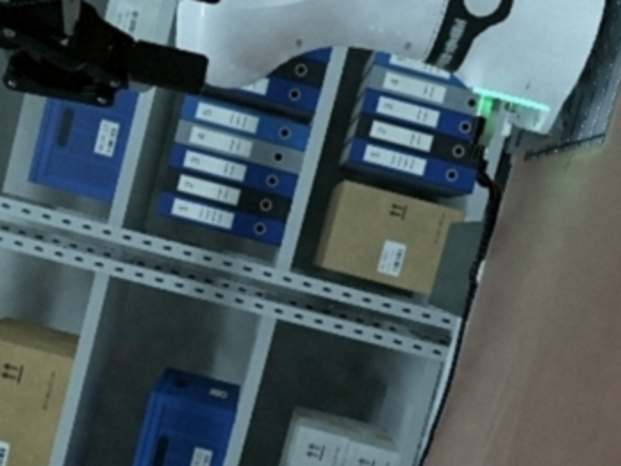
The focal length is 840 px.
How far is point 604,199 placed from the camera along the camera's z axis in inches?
29.43

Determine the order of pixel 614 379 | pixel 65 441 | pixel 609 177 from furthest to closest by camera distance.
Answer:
1. pixel 65 441
2. pixel 609 177
3. pixel 614 379

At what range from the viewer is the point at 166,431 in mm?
2061

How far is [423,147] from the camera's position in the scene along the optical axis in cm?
209.5

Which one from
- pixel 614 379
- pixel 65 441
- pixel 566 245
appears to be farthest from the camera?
pixel 65 441

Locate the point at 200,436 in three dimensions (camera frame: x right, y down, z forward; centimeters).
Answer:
(-27.4, 50.8, 206.6)

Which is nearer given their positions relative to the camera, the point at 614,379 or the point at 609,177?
the point at 614,379

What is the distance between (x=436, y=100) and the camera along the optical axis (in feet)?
6.879

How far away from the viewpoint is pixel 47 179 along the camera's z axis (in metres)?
2.050

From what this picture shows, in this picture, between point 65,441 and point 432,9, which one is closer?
point 432,9

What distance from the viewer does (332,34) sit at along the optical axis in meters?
0.837

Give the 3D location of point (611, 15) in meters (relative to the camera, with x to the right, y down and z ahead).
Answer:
(0.296, -0.213, 0.874)

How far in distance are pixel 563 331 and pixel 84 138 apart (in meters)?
1.548

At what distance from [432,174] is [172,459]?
3.138 ft

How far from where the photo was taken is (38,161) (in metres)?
2.049

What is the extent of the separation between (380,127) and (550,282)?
1310mm

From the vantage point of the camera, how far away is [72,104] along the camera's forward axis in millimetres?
2052

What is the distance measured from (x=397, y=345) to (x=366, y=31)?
1326mm

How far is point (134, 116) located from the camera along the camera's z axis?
6.663ft

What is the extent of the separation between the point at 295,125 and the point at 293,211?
20.8 centimetres

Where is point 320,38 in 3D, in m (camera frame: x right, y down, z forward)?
(0.009, -0.187, 0.840)

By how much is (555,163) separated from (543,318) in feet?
0.602
